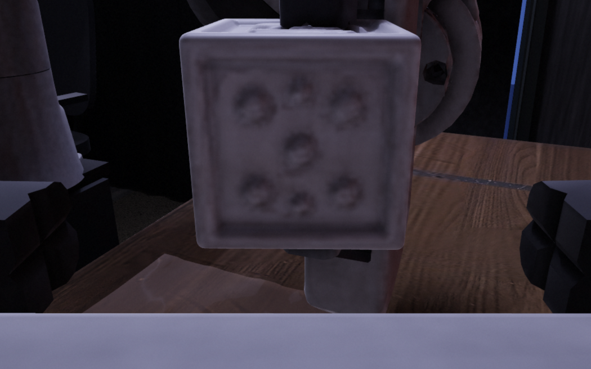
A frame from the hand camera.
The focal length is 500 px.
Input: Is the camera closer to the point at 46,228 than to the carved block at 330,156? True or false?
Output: true
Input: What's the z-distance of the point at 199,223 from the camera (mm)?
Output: 122 millimeters
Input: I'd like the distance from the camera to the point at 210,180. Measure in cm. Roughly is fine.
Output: 12 centimeters
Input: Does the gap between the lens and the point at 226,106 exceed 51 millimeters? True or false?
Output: true
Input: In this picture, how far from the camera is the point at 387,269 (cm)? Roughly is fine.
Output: 20 centimeters
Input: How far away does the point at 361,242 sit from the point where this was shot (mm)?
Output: 122 millimeters
